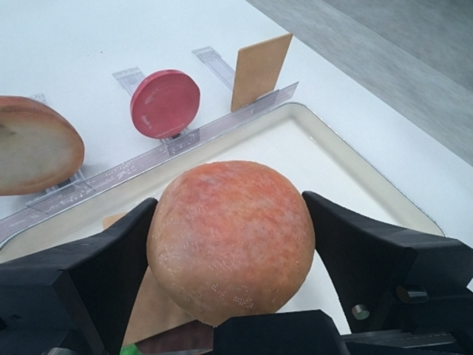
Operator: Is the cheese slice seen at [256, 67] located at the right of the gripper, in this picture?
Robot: Yes
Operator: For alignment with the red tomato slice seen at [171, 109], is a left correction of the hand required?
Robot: Yes
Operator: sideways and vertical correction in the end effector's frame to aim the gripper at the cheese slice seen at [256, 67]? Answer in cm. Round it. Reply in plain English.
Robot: The in-plane displacement from the gripper axis to the cheese slice seen at [256, 67] amounts to 4 cm to the right and 9 cm up.
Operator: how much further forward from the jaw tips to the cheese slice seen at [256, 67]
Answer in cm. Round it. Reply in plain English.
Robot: The forward offset of the cheese slice seen at [256, 67] from the gripper's fingertips along the tool axis is 17 cm.
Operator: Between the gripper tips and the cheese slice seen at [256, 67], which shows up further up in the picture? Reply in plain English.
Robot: The cheese slice seen at [256, 67] is further up in the picture.
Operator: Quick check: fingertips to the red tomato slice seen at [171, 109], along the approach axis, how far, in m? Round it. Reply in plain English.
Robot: The gripper's remaining advance to be level with the red tomato slice seen at [171, 109] is 0.12 m.
